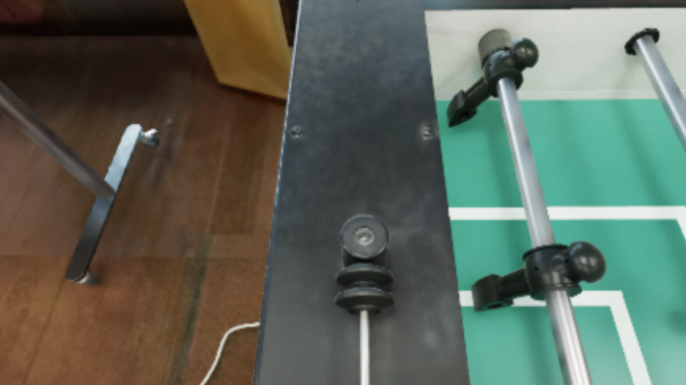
How much is the distance from the surface at column 323, row 365 to the foosball rod at column 542, row 274? 16.0 cm
Can you measure the surface at column 74, row 371 to the surface at column 148, row 151? 76.7 cm
Between the foosball rod at column 542, row 274 and the surface at column 283, row 62, which is nearer the lens? the foosball rod at column 542, row 274
For this image, determine the depth of the surface at column 148, row 151. 142.9 cm
